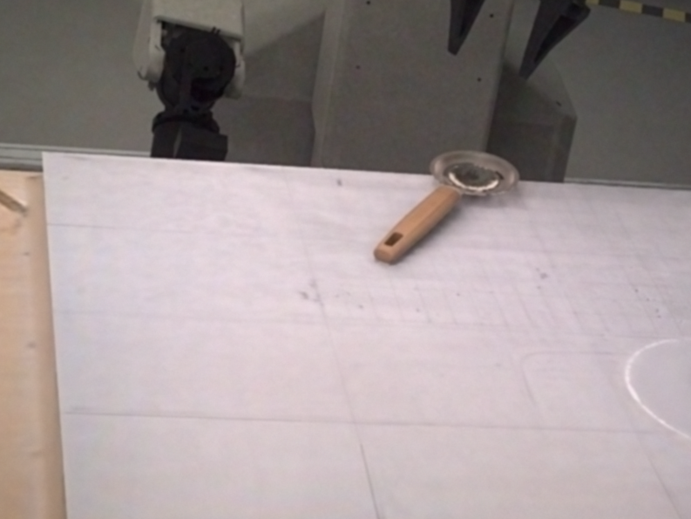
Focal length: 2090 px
Query: Need depth of the egg separator at x=485, y=174 from the camera.
Result: 1.72 m
Query: What's nearer the camera in this picture, point x=663, y=401 or point x=441, y=105?
Result: point x=663, y=401
Query: Which of the two, point x=268, y=78 or point x=689, y=475, is further from the camera?
Result: point x=268, y=78
Query: Which is nearer to us in this shot, point x=468, y=66 or point x=651, y=267?
Result: point x=651, y=267
Query: depth from camera for point x=527, y=345
Result: 1.50 m
